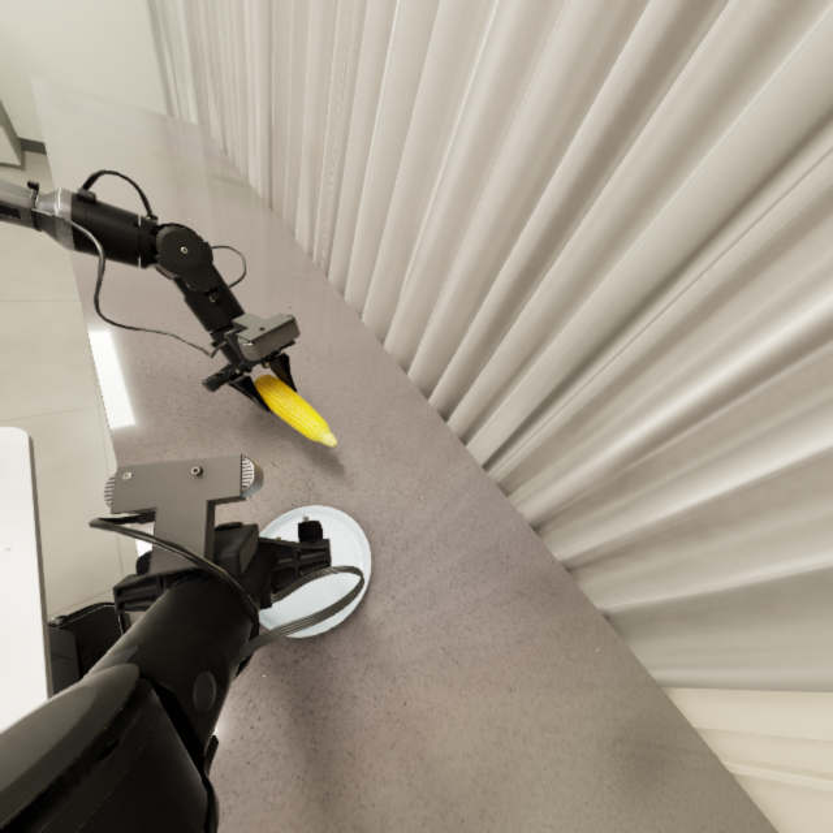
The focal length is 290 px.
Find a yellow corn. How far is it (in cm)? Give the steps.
Pixel: (283, 408)
Edge pixels: (256, 378), (336, 445)
Apparent span = √((336 - 256)² + (445 - 378)²) = 104 px
Real span ≈ 16.4 cm
Distance from the camera = focal length × real span / apparent span = 290 × 16.4 / 104 = 45.7 cm
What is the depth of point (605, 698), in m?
0.45
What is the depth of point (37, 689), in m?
0.34
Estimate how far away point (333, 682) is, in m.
0.35
